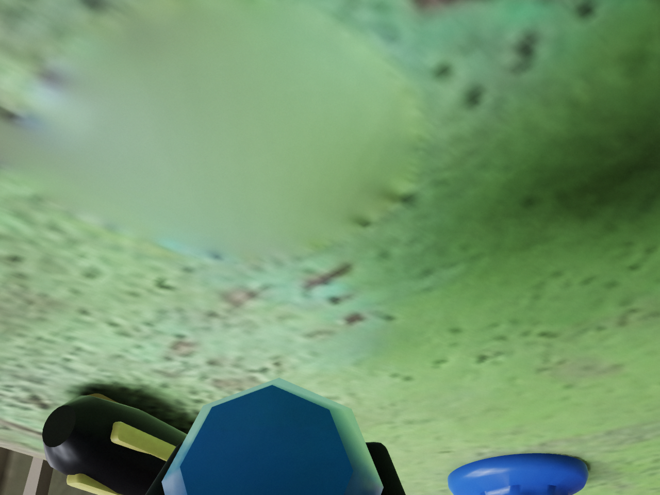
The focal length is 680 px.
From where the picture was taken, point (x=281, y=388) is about 3.6 inches away.
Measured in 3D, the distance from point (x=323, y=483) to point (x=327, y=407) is 0.4 inches.
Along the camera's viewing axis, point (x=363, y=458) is 3.7 inches out.
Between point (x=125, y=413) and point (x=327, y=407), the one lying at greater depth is point (x=125, y=413).
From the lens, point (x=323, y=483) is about 3.3 inches away.
